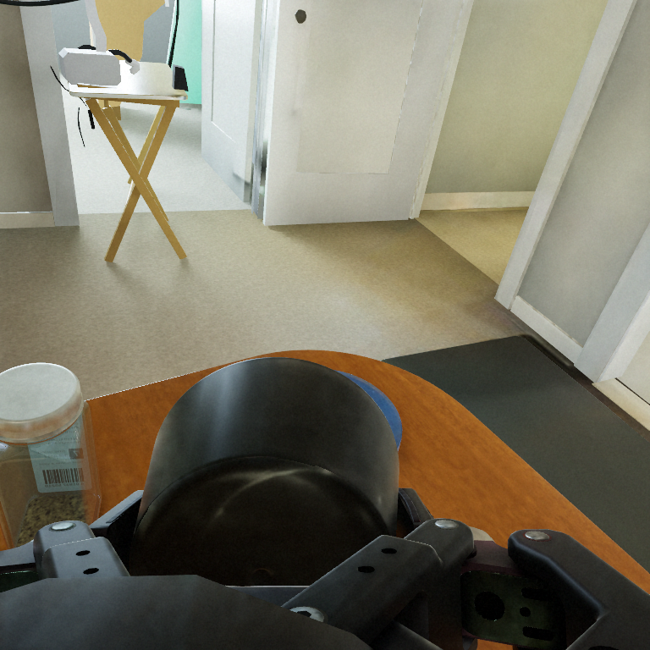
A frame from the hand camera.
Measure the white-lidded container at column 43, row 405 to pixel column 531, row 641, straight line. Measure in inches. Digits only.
8.6
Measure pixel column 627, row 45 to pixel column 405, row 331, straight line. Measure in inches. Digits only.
45.4
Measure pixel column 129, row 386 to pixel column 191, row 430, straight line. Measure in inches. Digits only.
58.0
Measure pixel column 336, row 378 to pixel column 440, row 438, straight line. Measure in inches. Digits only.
11.4
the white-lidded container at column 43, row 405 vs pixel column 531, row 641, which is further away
white-lidded container at column 43, row 405
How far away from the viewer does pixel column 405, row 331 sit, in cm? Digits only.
193.9
